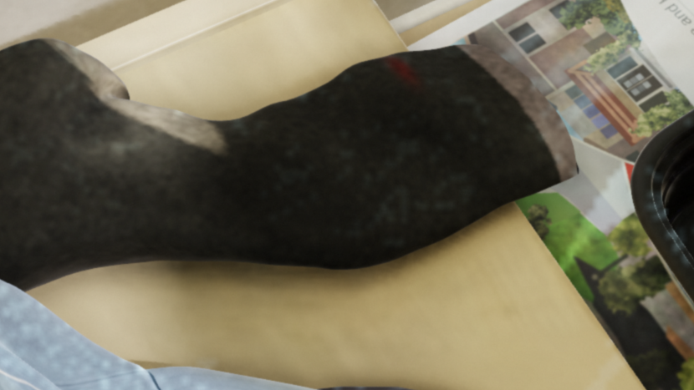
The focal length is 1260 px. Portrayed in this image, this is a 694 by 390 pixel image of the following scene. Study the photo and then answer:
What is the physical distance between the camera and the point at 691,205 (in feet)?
1.634

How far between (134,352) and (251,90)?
11.3 cm

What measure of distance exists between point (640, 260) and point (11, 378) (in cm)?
26.6

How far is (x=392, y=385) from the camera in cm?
43.2

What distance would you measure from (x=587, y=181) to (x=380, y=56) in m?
0.098

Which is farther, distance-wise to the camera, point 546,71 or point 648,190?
point 546,71

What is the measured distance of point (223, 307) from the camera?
445 mm

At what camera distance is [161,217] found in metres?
0.419

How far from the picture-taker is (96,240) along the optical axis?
42.1cm

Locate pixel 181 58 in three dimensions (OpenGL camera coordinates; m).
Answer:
(-0.064, 0.053, -0.495)

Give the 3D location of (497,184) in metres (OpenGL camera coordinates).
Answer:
(0.054, 0.004, -0.450)

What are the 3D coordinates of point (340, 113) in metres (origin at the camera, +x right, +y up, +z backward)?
(-0.002, 0.029, -0.450)

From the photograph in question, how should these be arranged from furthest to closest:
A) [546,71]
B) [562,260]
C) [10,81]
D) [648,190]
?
[546,71] → [562,260] → [648,190] → [10,81]

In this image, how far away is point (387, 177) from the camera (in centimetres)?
43.9

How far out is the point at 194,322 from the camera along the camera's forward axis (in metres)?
0.443

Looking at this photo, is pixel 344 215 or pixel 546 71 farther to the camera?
pixel 546 71

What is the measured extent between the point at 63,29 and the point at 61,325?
0.910 feet

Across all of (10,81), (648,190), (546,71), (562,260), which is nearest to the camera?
(10,81)

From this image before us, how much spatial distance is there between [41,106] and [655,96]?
0.255 m

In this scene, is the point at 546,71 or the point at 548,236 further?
the point at 546,71

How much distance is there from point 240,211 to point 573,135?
0.165 metres

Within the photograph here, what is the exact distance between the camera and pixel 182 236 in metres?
0.419

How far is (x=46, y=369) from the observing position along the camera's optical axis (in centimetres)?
34.6
